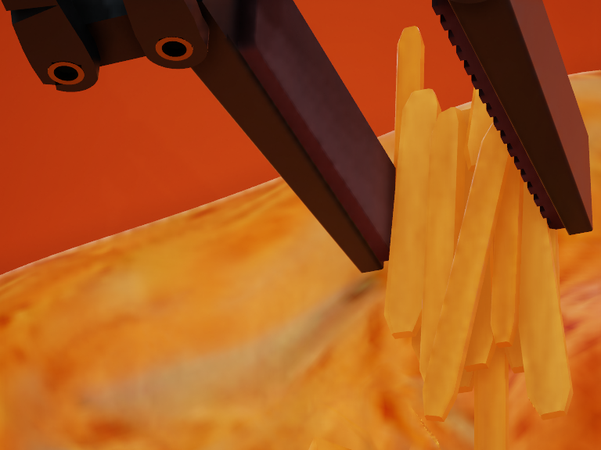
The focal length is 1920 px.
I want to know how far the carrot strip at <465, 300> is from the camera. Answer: 34.3cm
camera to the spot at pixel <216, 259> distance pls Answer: 50.0cm
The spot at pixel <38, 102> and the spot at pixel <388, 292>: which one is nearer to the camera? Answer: the spot at pixel <388, 292>
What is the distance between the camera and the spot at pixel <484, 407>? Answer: 34.1cm
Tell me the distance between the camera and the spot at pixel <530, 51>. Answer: 31.4cm
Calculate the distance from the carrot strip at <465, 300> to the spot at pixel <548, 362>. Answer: 1.9cm
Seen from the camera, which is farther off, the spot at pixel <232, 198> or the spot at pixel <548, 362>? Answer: the spot at pixel <232, 198>
